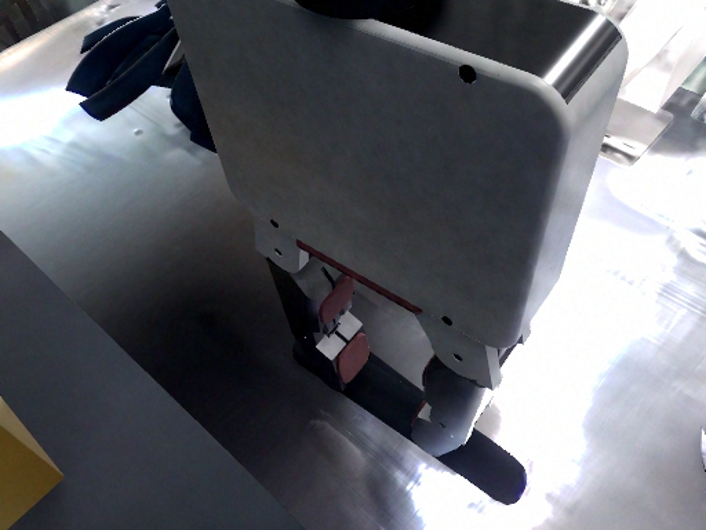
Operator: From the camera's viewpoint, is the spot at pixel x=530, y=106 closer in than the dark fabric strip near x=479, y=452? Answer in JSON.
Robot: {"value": true}
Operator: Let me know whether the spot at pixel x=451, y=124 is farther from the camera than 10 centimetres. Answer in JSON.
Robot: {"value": true}
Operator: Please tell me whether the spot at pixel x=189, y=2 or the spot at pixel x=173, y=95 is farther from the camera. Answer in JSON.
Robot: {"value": "spot at pixel x=173, y=95"}
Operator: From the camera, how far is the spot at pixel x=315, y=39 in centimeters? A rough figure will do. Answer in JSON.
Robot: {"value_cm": 19}
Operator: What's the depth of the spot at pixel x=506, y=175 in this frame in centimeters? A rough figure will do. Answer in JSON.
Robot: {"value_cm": 18}
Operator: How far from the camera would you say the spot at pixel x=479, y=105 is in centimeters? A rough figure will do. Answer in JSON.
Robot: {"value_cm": 16}
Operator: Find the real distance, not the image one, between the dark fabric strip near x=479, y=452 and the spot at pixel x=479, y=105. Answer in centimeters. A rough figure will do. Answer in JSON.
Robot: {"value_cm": 30}
